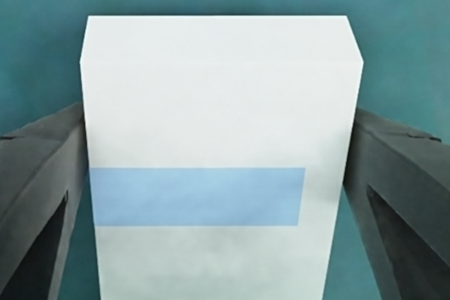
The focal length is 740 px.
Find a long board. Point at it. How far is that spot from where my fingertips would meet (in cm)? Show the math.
Where the fingertips would meet: at (214, 83), depth ~ 16.0 cm
Long board: at (258, 198), depth ~ 15.6 cm
Forward = object depth - fingertip depth = 15.6 - 16.0 = -0.4 cm
Right of the fingertips ~ 0.9 cm
Down from the fingertips ~ 2.4 cm
Distance = sqrt(forward**2 + right**2 + down**2) = sqrt((-0.4)**2 + 0.9**2 + 2.4**2) = 2.6 cm
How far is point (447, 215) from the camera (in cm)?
10.6
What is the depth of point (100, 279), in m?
0.171
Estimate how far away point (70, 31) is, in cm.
17.3
